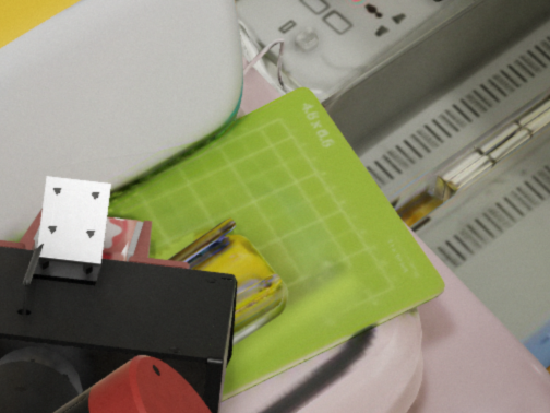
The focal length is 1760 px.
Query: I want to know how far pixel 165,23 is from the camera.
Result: 84.4 cm
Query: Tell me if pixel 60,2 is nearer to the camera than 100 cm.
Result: yes
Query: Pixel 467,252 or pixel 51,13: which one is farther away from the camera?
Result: pixel 467,252
